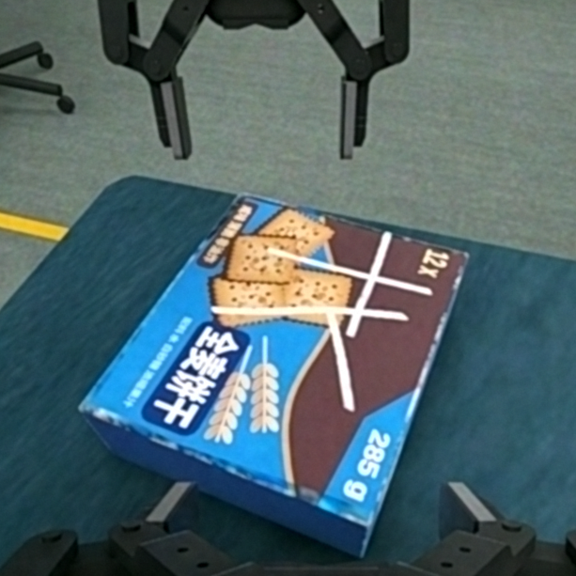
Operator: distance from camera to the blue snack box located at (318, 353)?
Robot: 9.5 in
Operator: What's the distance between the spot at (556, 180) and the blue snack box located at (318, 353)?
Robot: 64.0 in
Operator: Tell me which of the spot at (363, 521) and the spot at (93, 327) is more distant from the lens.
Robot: the spot at (93, 327)
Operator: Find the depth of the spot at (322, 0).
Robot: 10.3 in
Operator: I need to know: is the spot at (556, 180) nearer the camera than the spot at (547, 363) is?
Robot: no
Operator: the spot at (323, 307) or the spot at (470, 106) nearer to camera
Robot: the spot at (323, 307)
